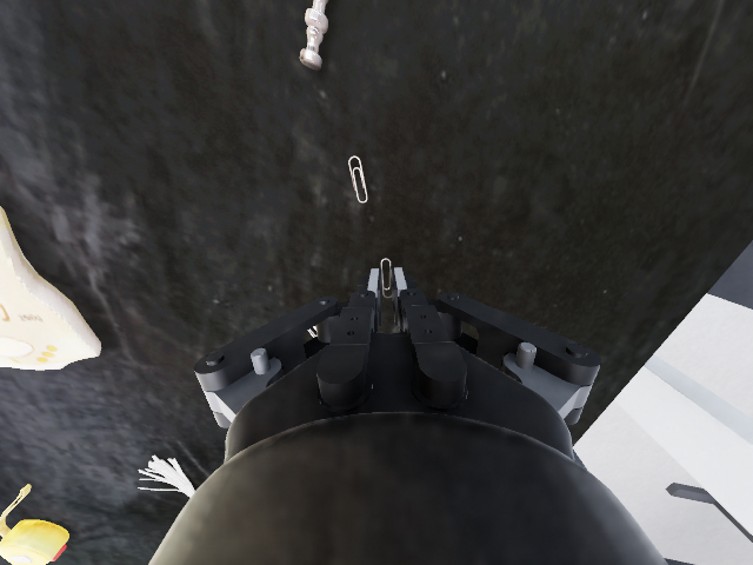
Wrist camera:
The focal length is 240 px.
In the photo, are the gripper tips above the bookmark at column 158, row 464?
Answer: yes
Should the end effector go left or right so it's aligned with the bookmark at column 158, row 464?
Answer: left
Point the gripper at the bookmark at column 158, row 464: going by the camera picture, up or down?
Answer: down
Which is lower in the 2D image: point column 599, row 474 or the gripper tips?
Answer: point column 599, row 474
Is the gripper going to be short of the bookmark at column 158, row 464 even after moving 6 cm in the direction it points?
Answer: no
